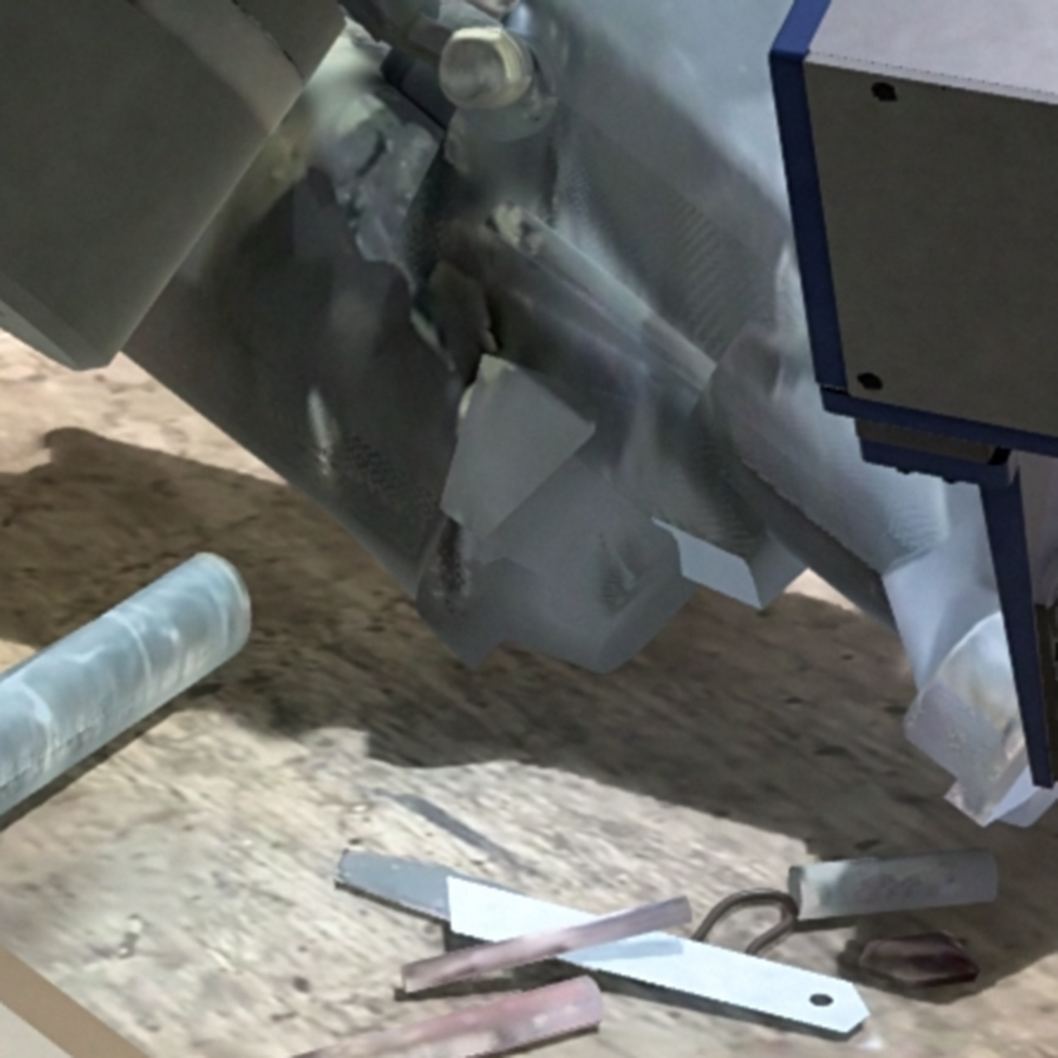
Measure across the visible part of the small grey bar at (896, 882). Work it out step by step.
Actual size ≈ 4.4 cm
Edge pixels: (788, 893), (996, 873)
Size in the image = √((996 − 788)² + (893 − 873)²) = 209 px
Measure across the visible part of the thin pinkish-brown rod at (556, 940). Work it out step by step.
Actual size ≈ 6.2 cm
Edge pixels: (401, 979), (689, 908)
Size in the image = √((689 − 401)² + (979 − 908)²) = 297 px
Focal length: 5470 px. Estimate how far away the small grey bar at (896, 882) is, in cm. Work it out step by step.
Depth = focal length × actual size / size in the image = 5470 × 4.4 / 209 = 115.2 cm
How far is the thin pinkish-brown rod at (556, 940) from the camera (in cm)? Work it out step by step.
Depth = focal length × actual size / size in the image = 5470 × 6.2 / 297 = 114.2 cm
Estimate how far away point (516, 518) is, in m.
1.206
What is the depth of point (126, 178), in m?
0.507
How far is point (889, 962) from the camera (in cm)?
114.6
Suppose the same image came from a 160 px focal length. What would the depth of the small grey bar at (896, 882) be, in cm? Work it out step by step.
Depth = focal length × actual size / size in the image = 160 × 4.4 / 209 = 3.4 cm
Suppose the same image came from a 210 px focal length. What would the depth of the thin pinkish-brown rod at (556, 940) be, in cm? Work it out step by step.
Depth = focal length × actual size / size in the image = 210 × 6.2 / 297 = 4.4 cm
